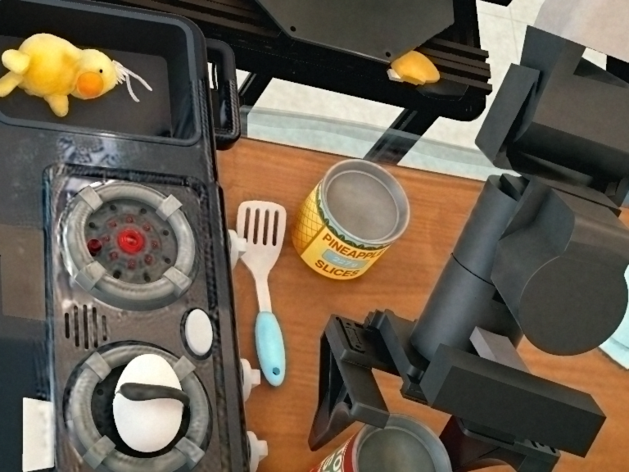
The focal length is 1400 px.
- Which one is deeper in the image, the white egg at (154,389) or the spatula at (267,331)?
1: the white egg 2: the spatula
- 2
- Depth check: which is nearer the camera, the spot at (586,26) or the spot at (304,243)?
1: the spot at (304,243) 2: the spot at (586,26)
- 2
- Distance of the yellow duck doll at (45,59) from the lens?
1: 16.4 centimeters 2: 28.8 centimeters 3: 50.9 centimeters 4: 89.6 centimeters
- 4
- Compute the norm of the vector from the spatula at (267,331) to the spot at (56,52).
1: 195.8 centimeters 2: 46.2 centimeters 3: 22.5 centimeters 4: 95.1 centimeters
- 3
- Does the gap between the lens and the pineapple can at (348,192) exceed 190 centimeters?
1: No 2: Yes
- 1
